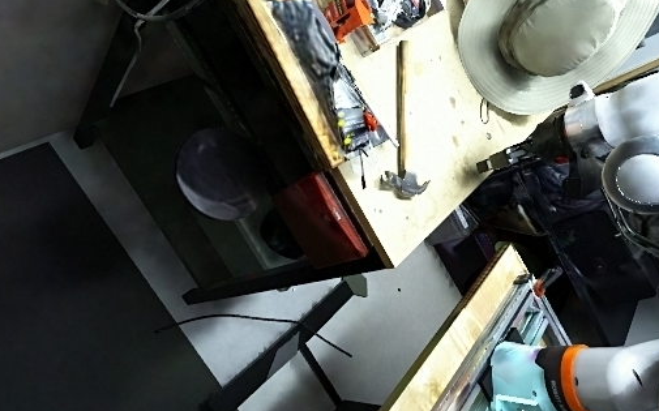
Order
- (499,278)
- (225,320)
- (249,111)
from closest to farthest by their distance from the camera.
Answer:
(249,111)
(499,278)
(225,320)

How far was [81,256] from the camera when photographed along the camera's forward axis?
1268 millimetres

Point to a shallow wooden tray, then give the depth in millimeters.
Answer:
(336,157), 630 millimeters

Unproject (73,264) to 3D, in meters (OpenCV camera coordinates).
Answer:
(-0.715, 0.165, 1.252)

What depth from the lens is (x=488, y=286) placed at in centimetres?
99.6

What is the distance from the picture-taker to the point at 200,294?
1278 mm

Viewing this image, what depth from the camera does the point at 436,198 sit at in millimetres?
772

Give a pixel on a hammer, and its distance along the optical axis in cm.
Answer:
(407, 153), 72.6 cm

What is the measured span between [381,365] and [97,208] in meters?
1.19

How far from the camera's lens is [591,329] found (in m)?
1.96

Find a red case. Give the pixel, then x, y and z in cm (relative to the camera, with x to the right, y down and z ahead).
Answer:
[325,238], at (-0.6, 5.3, 71.7)

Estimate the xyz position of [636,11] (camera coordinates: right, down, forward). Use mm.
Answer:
(575, -364, 825)

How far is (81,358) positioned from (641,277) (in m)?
1.79

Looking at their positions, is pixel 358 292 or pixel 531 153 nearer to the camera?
pixel 531 153

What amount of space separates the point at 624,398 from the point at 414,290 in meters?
1.29

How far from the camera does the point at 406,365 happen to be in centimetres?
183.7

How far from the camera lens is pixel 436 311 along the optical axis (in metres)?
2.02

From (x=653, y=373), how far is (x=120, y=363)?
4.112ft

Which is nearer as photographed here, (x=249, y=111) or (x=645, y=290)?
(x=249, y=111)

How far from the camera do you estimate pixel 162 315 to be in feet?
4.42
